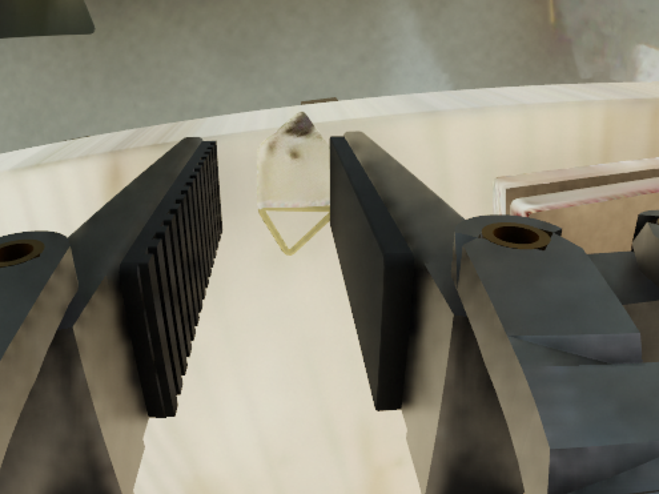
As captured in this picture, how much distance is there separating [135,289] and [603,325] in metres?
0.042

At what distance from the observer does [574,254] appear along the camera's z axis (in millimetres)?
39

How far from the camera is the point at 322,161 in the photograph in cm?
11.1

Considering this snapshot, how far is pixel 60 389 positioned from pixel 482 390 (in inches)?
1.38

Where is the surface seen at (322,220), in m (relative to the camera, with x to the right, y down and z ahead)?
(-0.001, -0.006, 0.117)

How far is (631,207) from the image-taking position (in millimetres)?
85

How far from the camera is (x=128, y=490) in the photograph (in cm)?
4.7

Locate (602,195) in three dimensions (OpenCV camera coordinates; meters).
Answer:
(0.048, -0.009, 0.085)

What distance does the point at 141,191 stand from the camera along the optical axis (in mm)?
71

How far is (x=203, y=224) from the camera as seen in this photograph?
0.286ft

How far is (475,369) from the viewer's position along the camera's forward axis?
0.135ft

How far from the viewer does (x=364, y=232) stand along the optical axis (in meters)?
0.066

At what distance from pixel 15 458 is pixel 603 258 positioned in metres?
0.061

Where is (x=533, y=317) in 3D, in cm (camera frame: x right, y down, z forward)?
(1.2, 0.4, 3.1)

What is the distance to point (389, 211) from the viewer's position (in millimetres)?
65
